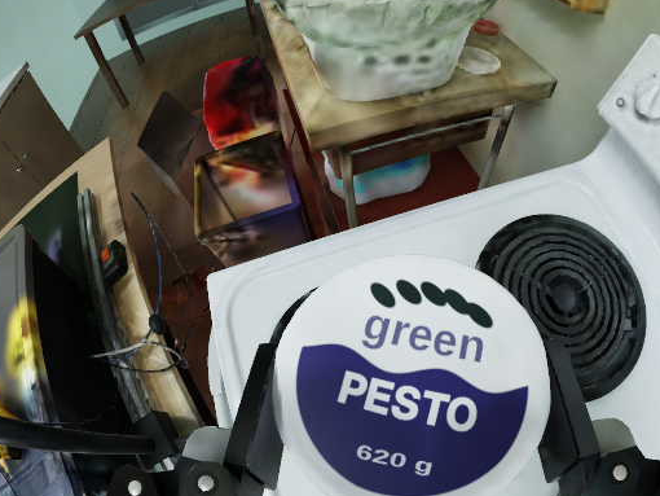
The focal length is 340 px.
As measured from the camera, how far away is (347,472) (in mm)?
71

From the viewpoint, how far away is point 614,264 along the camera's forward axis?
12.92 inches

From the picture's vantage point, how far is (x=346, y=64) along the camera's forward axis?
0.452 m

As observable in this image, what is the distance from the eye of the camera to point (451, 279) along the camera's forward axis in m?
0.092

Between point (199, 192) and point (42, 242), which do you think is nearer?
point (199, 192)

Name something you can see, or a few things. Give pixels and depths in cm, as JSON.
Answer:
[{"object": "cupboard door", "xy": [39, 136], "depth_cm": 122.6}, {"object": "large container", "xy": [353, 45], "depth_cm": 41.4}]

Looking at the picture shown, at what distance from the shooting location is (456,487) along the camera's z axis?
0.064 meters

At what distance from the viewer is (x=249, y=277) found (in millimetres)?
398

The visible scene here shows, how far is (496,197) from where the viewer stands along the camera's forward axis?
405 mm

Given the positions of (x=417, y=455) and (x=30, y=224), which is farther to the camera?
(x=30, y=224)

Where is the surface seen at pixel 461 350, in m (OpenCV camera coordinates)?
(0.033, 0.027, 0.081)

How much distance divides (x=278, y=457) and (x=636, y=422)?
16.30 inches

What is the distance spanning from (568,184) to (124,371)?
2.503 feet

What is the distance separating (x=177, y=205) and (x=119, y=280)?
3.653 feet

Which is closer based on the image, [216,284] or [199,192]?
[216,284]

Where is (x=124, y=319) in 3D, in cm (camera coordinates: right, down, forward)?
(-40.2, 13.7, 58.3)

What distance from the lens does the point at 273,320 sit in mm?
374

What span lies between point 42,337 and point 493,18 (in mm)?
1103
